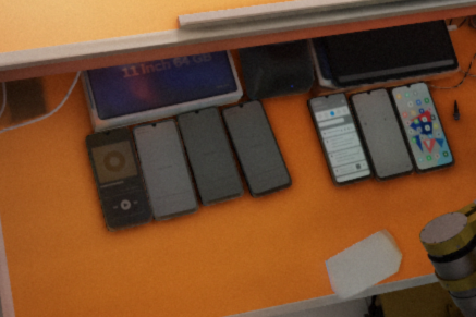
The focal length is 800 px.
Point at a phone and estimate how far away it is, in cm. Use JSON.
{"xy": [160, 180], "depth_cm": 138.1}
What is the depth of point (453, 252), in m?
1.093
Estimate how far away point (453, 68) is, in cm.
150.3
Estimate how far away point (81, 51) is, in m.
1.118
